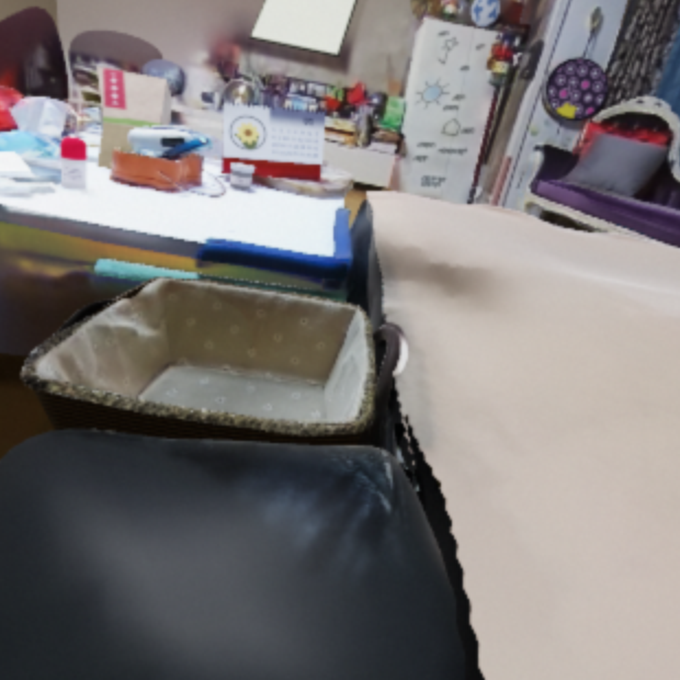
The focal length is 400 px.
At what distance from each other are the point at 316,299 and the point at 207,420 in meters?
0.19

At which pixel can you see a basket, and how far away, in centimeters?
[93,374], 34.1 centimeters

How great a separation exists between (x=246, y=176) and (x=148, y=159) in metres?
0.21

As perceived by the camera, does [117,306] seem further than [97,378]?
Yes

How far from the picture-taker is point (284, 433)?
27.1cm

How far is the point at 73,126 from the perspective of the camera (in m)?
0.88

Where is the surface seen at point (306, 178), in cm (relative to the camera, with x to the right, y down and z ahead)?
(-9.0, -41.4, 96.1)

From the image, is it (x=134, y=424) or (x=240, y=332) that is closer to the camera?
(x=134, y=424)

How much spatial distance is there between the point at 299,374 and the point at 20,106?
36.91 inches

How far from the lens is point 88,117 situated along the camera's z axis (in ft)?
3.11

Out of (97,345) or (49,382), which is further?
(97,345)

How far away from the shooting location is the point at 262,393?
0.42 meters

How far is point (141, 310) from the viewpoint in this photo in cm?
39.7

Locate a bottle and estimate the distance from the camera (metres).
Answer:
[75,150], 0.624 metres

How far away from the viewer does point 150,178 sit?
73.2 cm

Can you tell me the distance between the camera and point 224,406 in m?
0.40

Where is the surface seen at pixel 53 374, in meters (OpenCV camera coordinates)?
(-0.198, 0.018, 0.302)

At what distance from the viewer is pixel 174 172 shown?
0.73 metres

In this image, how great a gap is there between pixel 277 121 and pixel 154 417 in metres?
0.86
